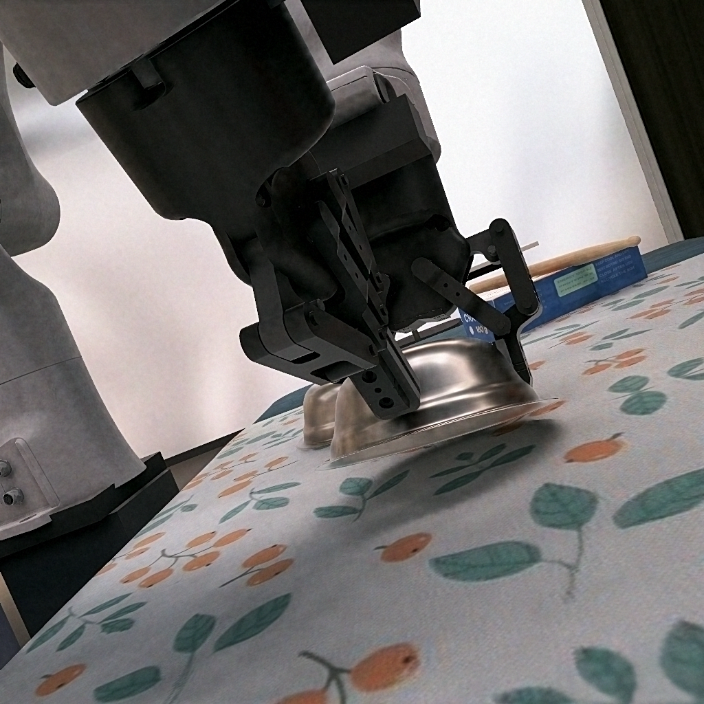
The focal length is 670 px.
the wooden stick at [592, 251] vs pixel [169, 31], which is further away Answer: The wooden stick at [592, 251]
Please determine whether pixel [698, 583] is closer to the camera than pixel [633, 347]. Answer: Yes
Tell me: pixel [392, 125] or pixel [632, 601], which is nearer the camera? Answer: Pixel [632, 601]
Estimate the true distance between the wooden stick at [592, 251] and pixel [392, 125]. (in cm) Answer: 43.3 cm
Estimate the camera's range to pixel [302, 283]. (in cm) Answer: 23.0 cm
